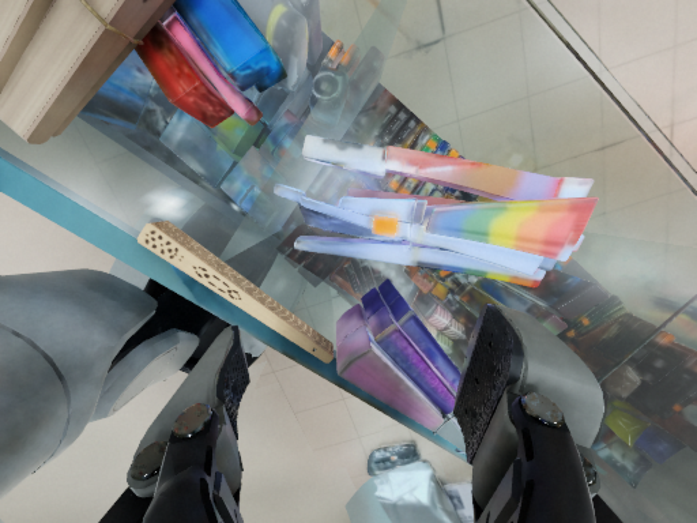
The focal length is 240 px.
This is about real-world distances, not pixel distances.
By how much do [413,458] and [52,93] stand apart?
1.978m

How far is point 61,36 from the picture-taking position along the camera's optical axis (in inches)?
4.72

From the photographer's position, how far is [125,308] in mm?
376

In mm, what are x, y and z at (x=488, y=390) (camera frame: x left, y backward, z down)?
(-47, -80, 43)

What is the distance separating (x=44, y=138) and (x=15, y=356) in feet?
0.858

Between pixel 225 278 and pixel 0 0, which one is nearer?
pixel 0 0

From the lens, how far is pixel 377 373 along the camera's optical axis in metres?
0.183

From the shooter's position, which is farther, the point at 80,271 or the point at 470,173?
the point at 80,271

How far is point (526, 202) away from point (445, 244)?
0.059 m

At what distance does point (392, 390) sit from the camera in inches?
7.49

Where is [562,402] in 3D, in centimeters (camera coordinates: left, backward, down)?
(-5.3, -6.0, 3.5)

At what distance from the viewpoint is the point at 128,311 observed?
1.236 ft

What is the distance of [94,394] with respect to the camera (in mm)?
312

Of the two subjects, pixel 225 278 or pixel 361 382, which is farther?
pixel 225 278

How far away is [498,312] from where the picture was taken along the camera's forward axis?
0.253 ft

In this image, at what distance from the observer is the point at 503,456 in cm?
6.1

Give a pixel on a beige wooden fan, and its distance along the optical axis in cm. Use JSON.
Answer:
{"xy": [234, 286], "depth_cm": 21.7}

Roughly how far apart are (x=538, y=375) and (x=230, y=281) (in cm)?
21.9
